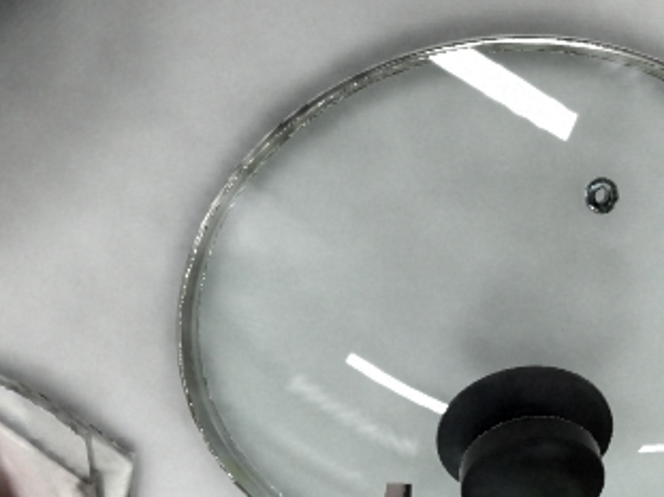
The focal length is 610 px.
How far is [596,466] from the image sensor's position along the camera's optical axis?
0.157 meters

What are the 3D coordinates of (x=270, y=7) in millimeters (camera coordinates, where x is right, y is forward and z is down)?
(-19, 168, -70)

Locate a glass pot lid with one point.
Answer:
[453, 308]

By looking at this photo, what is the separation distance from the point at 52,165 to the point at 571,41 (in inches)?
6.69

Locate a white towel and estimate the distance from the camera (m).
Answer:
[20, 431], 0.245 m

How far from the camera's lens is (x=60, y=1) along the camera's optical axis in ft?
0.569

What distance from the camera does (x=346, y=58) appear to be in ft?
0.564

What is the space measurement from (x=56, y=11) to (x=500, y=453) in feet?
0.629

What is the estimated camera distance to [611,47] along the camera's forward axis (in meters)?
0.146

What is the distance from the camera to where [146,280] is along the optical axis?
0.708 feet

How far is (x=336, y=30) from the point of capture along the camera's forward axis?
0.554 ft

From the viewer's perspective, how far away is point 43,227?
21.2 cm

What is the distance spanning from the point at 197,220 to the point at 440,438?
107 mm

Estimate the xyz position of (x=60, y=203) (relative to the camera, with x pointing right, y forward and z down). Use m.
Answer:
(-0.097, 0.206, -0.018)

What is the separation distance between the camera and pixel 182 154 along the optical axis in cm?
19.2
